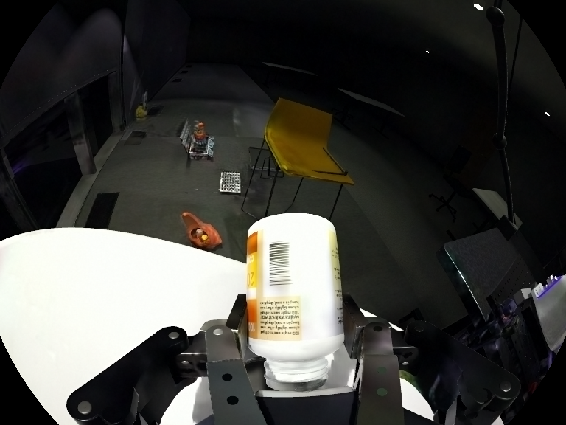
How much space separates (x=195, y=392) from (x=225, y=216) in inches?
62.15

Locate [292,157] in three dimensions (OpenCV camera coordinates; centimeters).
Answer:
(5.0, -27.8, 105.3)

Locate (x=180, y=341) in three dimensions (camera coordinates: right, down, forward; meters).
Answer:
(-0.039, 0.050, 0.065)

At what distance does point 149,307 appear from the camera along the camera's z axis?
0.133 m

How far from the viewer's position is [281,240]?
105 millimetres

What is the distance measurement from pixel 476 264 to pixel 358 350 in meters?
0.425

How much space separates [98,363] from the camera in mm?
84

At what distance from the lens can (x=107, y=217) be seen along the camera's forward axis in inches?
50.88

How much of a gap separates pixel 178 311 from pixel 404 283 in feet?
6.072

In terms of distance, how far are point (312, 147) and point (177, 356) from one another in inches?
50.63

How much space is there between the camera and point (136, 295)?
0.136 metres

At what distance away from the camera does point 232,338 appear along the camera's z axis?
72 millimetres

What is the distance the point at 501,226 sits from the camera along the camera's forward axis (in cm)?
46.3

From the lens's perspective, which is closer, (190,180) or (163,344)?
(163,344)

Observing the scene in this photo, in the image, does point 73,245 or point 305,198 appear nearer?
point 73,245

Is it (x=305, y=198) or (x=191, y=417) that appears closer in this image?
(x=191, y=417)

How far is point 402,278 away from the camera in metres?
1.559
